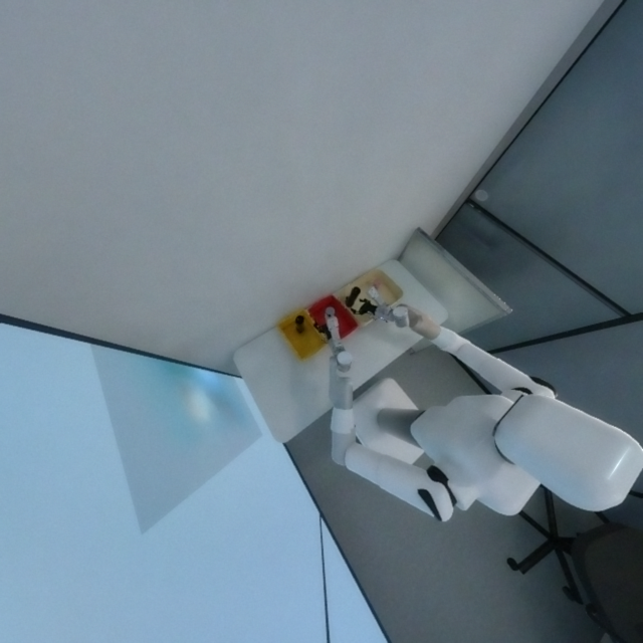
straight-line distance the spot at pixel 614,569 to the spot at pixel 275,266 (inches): 88
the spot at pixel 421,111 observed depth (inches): 20
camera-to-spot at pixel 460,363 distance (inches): 70
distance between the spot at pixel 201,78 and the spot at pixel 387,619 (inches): 97
